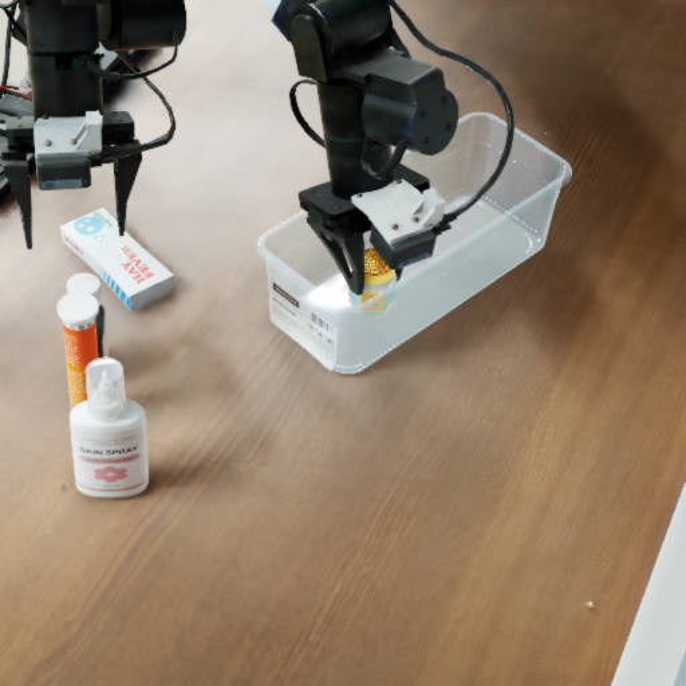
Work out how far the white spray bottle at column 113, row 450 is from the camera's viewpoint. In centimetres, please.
131cm
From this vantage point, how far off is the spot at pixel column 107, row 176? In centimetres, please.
165cm
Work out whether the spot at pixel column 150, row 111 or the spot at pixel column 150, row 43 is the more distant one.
The spot at pixel column 150, row 111
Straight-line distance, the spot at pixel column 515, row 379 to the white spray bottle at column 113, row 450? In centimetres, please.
40cm
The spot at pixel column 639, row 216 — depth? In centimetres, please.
166cm
